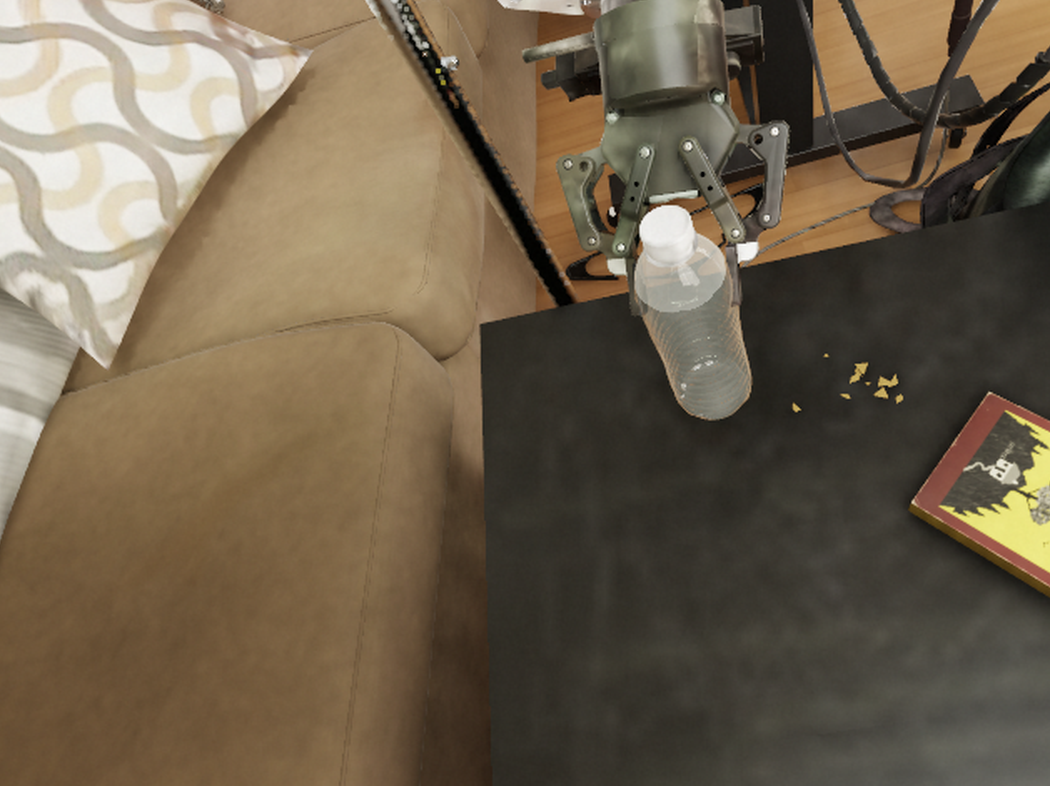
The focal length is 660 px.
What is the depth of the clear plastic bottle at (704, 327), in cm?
42.5
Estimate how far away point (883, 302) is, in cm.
56.4
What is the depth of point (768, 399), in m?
0.552
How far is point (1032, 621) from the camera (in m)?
0.437
